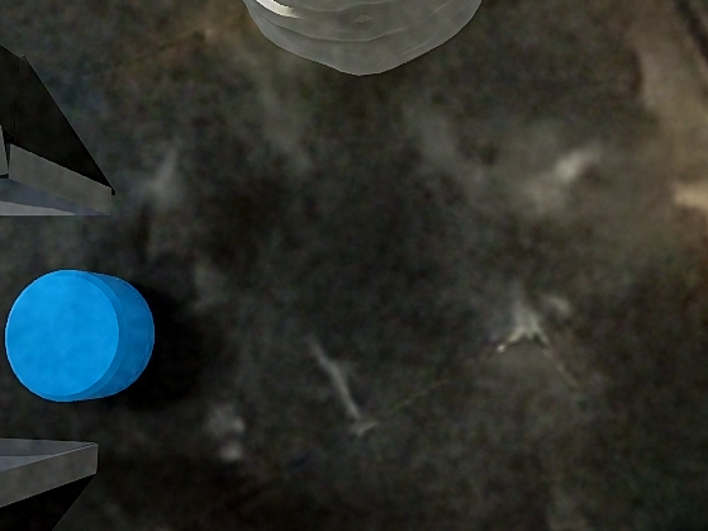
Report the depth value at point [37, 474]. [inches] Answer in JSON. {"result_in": 5}
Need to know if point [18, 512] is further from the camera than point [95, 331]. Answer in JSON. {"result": false}
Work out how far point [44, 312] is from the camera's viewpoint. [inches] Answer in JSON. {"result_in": 6}
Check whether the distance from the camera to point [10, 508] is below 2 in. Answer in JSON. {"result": false}
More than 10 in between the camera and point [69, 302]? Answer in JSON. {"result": false}
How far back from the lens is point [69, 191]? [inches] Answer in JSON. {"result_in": 6}
